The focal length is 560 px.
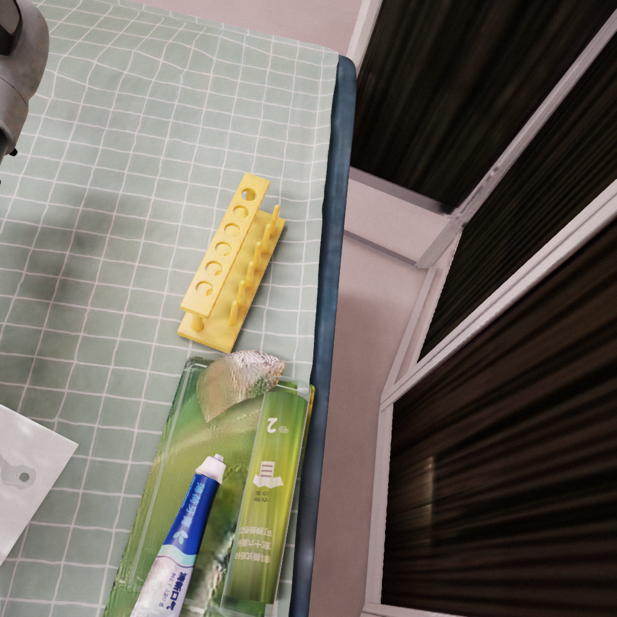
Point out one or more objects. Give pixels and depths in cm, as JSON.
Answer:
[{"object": "yellow test tube rack", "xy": [214, 302], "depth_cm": 69.3}]

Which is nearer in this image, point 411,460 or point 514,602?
point 514,602

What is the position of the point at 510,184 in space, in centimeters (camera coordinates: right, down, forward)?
(44.7, -27.6, 124.9)

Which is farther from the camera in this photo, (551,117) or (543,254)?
(551,117)

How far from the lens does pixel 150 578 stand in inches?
23.38

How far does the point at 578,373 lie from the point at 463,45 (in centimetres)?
72.8

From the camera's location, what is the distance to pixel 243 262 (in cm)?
80.9

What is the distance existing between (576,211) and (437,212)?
29.18 inches

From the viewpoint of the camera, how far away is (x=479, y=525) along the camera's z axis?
0.868m

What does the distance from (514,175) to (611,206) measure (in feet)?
1.931

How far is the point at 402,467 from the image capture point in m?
1.272

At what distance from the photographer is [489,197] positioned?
4.566ft

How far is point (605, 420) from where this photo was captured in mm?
631

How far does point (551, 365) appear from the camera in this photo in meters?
0.761

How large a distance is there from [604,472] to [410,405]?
2.285 ft

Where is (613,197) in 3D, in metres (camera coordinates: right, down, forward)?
(0.373, -0.135, 0.689)

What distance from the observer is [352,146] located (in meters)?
1.426

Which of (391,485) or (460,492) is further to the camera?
(391,485)
